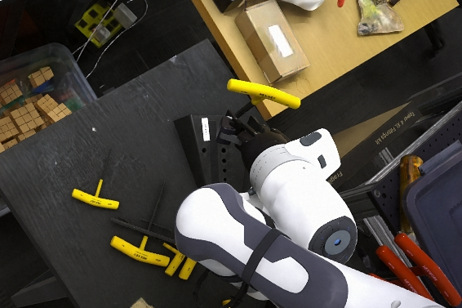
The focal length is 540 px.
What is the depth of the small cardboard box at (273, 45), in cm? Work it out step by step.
Physical span ≈ 16.5 cm
Endpoints: (251, 5), (291, 76)
Span in the image = sqrt((291 - 251)^2 + (76 - 5)^2) = 81 px
Distance = focal length * physical span / span in the image = 540 * 16.5 / 81 = 110.0 cm
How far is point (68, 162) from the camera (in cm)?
90.0
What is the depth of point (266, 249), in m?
0.551
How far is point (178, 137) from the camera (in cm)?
100.3
